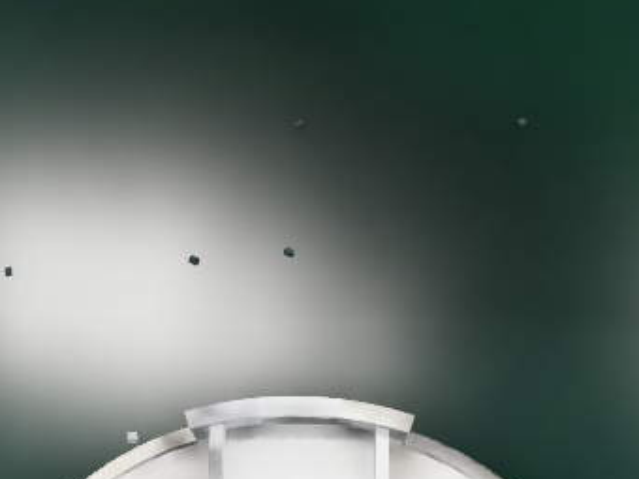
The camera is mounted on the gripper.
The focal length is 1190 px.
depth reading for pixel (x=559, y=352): 15.0cm
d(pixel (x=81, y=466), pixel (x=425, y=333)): 4.6cm
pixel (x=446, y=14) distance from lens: 16.3cm
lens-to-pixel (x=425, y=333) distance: 15.0cm
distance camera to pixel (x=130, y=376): 14.8cm
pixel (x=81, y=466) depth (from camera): 14.5cm
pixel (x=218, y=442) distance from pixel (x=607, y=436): 5.0cm
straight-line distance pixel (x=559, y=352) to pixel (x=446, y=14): 4.8cm
